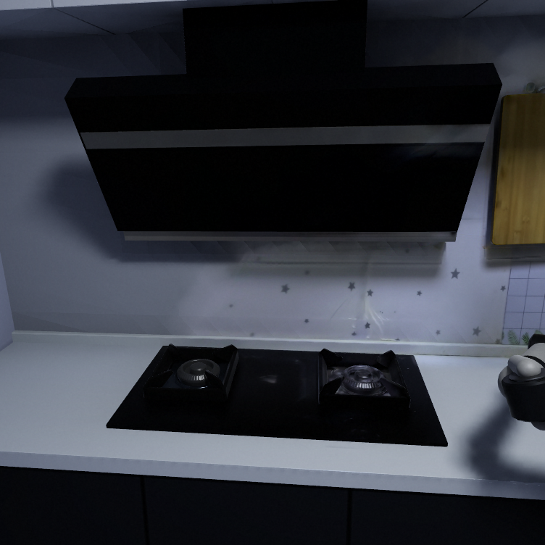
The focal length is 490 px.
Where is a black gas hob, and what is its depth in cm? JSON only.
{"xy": [259, 402], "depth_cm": 121.7}
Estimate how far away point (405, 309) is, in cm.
144.2
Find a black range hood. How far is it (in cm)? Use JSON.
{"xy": [243, 78], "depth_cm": 104.9}
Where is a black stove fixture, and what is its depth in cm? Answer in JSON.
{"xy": [326, 356], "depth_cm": 137.0}
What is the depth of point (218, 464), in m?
1.01
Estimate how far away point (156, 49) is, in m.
1.31
